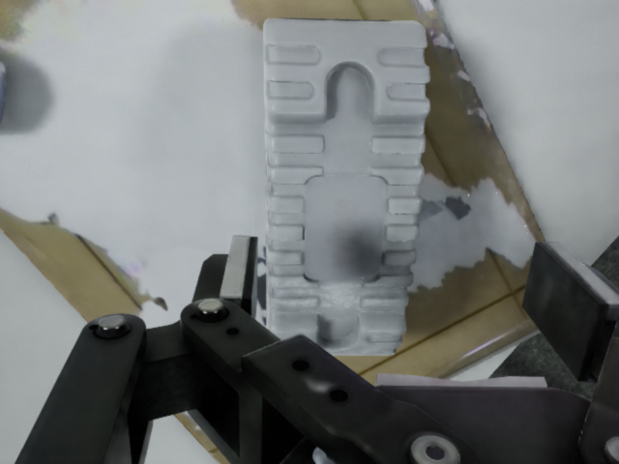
Estimate how far from the lens the grey whiteboard eraser near x=368, y=121 is. Measure in cm. Roughly is fine. Leave out the unit.
19

Is the spot at x=509, y=275 less than 50 cm out from the lens?
yes

Let me know whether the spot at x=91, y=225 is farther from the camera than 50 cm.
no

depth from camera for the spot at x=457, y=304
Measure in cm. Roughly is fine. Leave out the unit.
27

Next: the spot at x=306, y=196 or the spot at x=85, y=334, which is closer to the camera?
spot at x=85, y=334

